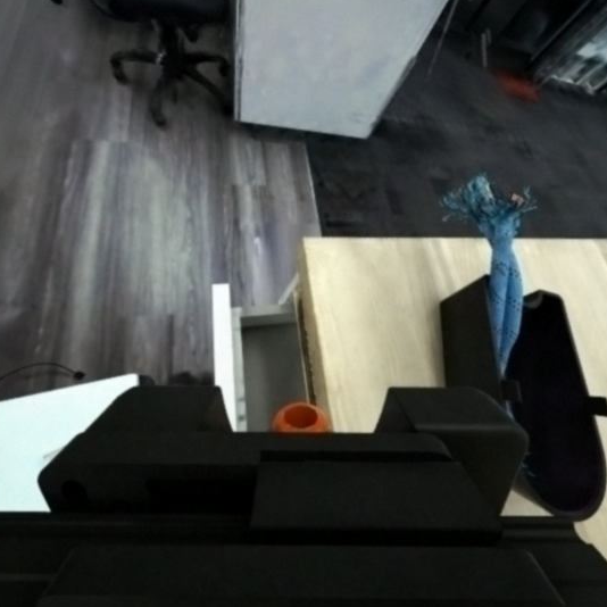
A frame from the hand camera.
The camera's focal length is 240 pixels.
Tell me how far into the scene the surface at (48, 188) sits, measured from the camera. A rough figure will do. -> 37in
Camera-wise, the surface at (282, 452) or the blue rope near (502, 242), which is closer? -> the surface at (282, 452)
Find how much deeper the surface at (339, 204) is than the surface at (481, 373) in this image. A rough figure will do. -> 45in
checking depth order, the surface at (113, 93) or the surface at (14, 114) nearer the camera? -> the surface at (14, 114)
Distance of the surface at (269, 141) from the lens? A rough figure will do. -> 52in
